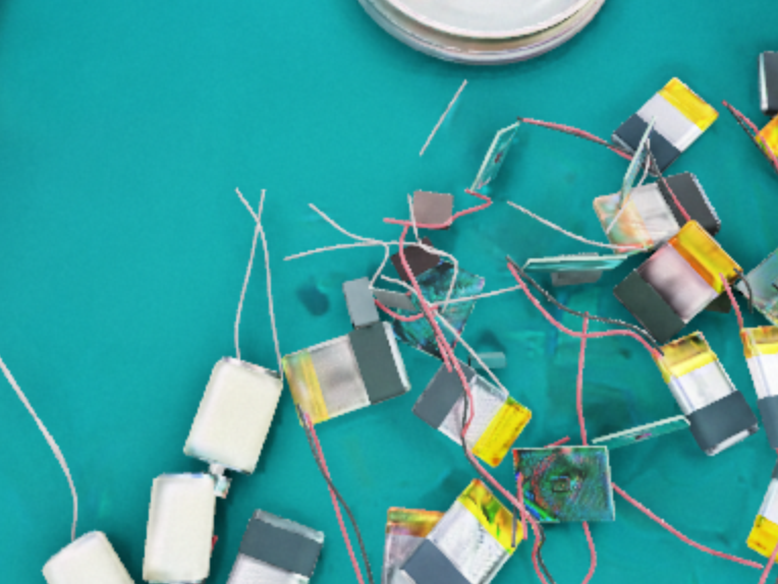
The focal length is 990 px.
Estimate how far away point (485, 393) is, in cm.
27.0
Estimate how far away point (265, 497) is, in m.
0.264
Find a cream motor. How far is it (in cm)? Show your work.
Location: (220, 442)
Opposite edges: (217, 496), (266, 247)
Size in pixels = sqrt((266 - 217)^2 + (496 - 247)^2) = 254 px
Actual size: about 6.6 cm
Depth = focal length * actual size / size in pixels = 990 * 6.6 / 254 = 25.7 cm
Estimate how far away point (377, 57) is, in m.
0.312
